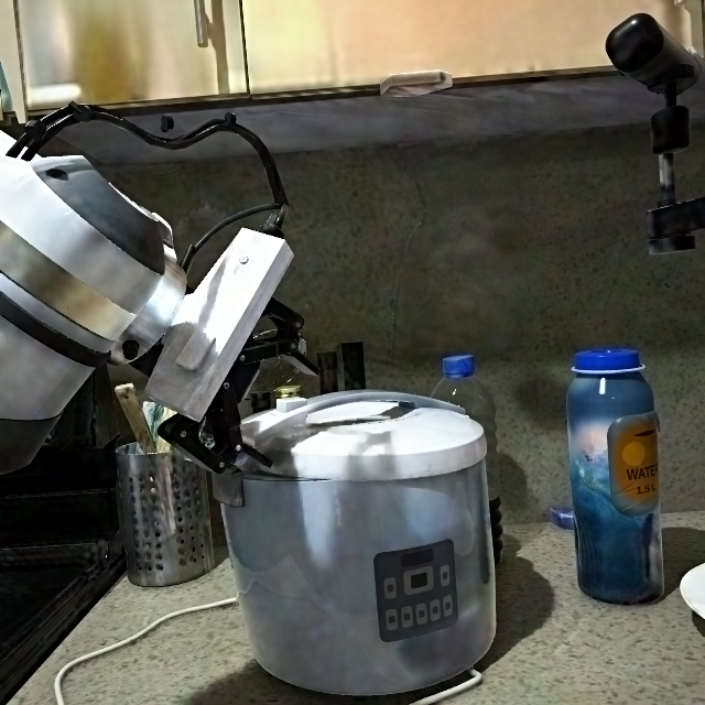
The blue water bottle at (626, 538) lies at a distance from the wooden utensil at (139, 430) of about sixty centimetres.
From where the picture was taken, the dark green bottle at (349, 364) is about ninety-one centimetres away.
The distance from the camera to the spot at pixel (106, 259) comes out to thirty-five centimetres.
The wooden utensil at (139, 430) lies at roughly eighty-nine centimetres from the camera.
